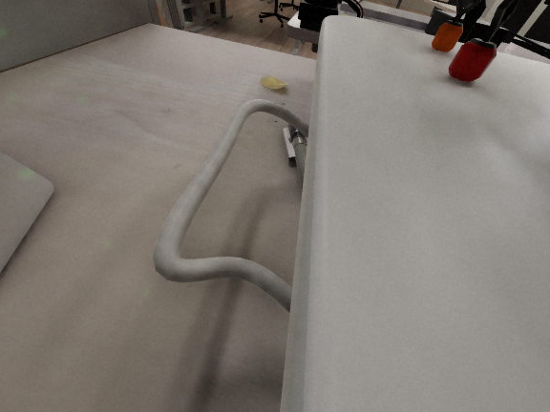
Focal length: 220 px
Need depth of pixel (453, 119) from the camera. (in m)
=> around 0.07 metres
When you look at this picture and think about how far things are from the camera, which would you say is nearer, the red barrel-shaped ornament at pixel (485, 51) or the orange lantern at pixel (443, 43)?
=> the red barrel-shaped ornament
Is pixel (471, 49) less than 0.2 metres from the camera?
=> yes
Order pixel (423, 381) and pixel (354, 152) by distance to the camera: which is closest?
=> pixel (423, 381)
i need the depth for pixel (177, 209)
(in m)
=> around 0.06 metres
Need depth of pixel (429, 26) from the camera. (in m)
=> around 0.54 metres
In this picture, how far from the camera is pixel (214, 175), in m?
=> around 0.07 metres
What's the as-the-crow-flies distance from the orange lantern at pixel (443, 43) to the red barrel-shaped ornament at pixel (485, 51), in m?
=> around 0.07 metres
